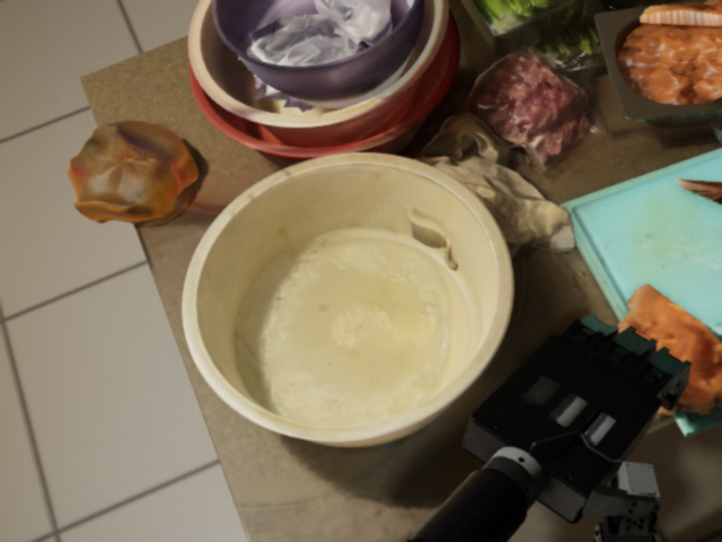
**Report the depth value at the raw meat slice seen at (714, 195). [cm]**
approx. 111.0 centimeters

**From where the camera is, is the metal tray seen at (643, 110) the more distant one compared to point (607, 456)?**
yep

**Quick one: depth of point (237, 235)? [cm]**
approx. 107.7 centimeters

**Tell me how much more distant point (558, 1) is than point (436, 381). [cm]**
approx. 16.0 centimeters

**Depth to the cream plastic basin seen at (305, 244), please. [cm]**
approx. 115.6 centimeters

